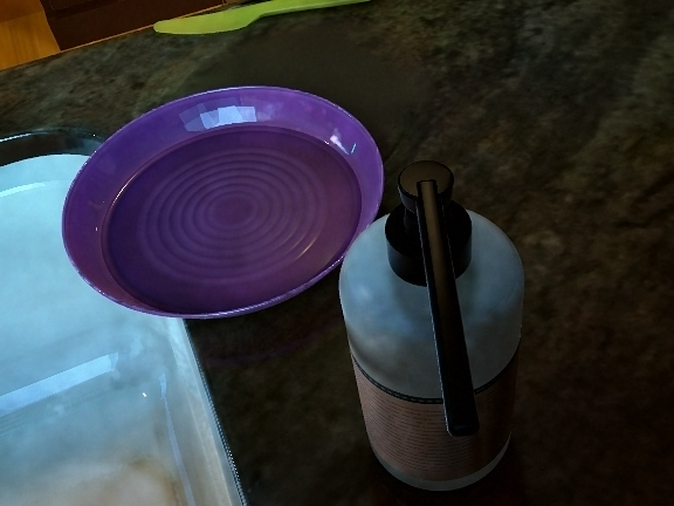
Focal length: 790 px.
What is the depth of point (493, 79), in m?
0.535
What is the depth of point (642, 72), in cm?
53.0
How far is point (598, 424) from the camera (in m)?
0.369
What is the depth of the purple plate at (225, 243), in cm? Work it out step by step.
Physical span: about 18.5 cm
Edges: (67, 255), (379, 151)
Span in pixels = sqrt((379 - 67)^2 + (255 - 151)^2) = 329 px
Distance from the camera = focal length * physical span / span in pixels = 790 * 18.5 / 329 = 44.4 cm
